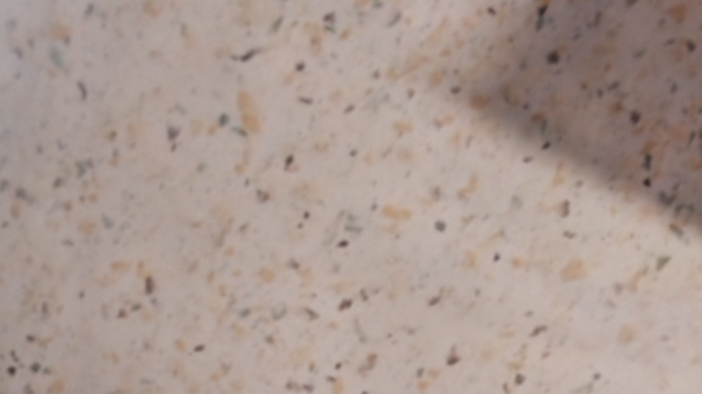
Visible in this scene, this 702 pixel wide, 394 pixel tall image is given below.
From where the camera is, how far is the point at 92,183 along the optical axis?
0.144m

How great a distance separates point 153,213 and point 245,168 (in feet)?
0.065

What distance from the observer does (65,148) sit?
0.143 meters

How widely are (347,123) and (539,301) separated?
51mm

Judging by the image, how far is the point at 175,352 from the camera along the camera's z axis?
151 mm

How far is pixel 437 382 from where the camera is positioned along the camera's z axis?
0.501 ft

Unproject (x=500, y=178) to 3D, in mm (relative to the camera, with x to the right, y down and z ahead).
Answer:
(28, -3, 145)

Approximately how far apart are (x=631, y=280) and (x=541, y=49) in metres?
0.048

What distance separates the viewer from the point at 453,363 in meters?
0.152

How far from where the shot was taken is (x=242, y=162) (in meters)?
0.144

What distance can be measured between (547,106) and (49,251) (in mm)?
99

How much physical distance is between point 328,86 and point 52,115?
0.052 m

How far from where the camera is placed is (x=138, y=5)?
13.8 centimetres

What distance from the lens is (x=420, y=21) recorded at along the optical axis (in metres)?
0.139

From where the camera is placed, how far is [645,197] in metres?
0.146

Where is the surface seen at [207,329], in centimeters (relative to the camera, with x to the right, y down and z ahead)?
(-2.8, 2.6, 15.0)

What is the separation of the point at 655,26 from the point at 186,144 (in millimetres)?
89

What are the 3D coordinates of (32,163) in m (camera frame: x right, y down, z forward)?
(-0.060, -0.006, 0.143)
